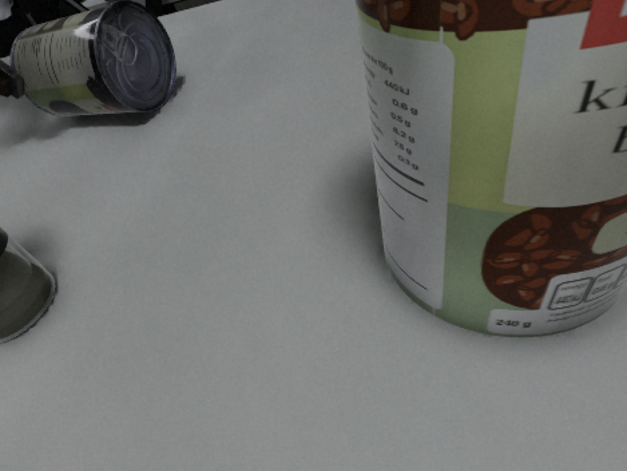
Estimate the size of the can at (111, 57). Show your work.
True span ≈ 12.7 cm
Edges: (10, 62), (175, 54)
Span in pixels = sqrt((175 - 10)^2 + (62 - 54)^2) = 165 px
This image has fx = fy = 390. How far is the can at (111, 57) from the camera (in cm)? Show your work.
Distance from the camera = focal length * true span / span in pixels = 390 * 12.7 / 165 = 30.0 cm
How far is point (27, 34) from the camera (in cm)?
29.8
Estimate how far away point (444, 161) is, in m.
0.081
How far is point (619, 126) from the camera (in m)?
0.063
